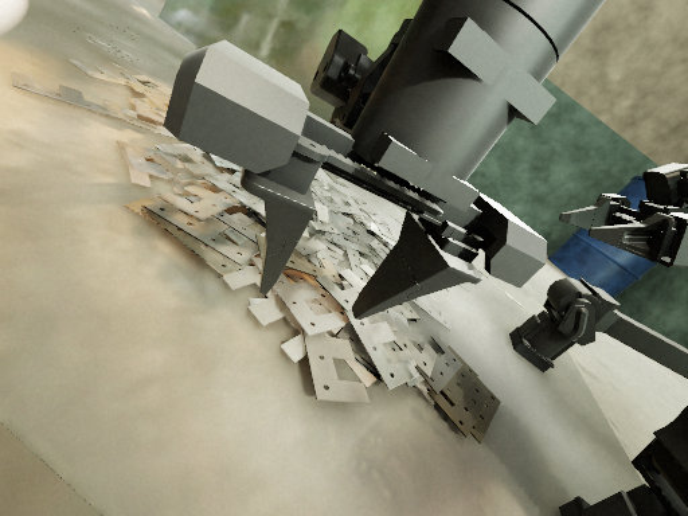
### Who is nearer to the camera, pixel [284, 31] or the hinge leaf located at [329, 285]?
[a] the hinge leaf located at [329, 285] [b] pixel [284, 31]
a

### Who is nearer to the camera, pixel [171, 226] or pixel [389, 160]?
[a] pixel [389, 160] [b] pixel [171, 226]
a

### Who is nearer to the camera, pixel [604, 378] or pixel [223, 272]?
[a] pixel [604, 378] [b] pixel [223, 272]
b

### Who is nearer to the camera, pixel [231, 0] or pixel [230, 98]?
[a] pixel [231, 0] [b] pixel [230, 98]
b

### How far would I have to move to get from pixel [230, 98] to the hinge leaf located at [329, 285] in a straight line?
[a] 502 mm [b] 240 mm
b

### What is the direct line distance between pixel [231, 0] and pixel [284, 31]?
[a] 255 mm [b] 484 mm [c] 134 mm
a

